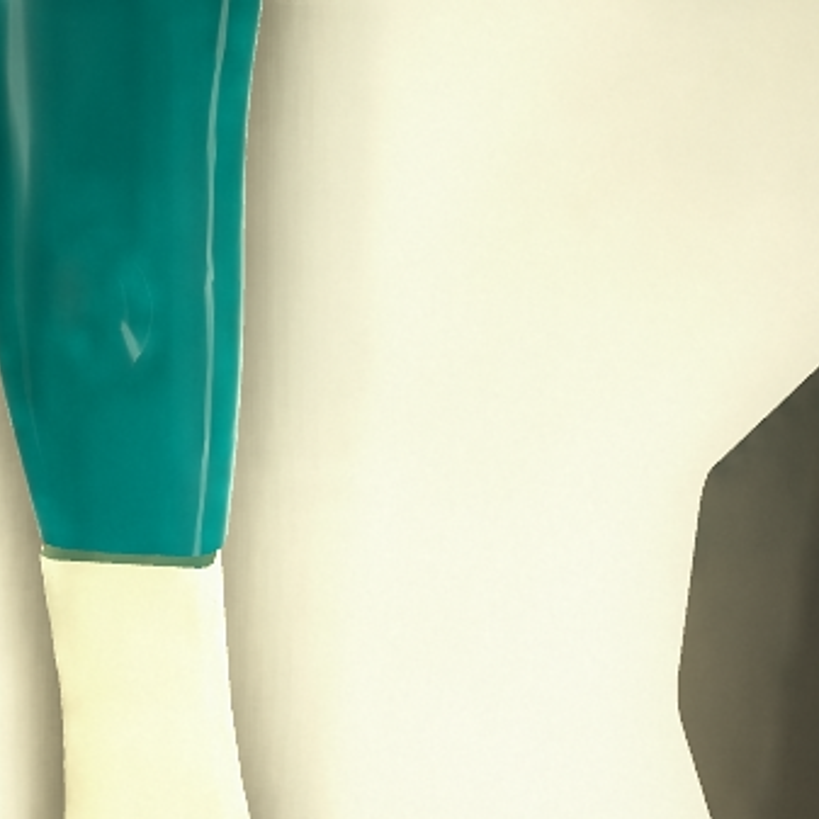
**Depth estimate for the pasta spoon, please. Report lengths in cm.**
9.9 centimeters

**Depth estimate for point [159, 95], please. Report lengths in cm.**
9.7 centimeters

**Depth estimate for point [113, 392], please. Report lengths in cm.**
10.4 centimeters

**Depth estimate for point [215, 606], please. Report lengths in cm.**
11.2 centimeters

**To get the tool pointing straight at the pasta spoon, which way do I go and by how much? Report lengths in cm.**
left by 0.7 centimeters; up by 0.6 centimeters

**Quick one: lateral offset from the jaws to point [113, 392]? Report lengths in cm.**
left by 0.7 centimeters

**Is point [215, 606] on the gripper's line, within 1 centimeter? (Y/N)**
N

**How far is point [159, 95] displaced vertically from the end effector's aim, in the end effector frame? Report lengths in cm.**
up by 1.1 centimeters

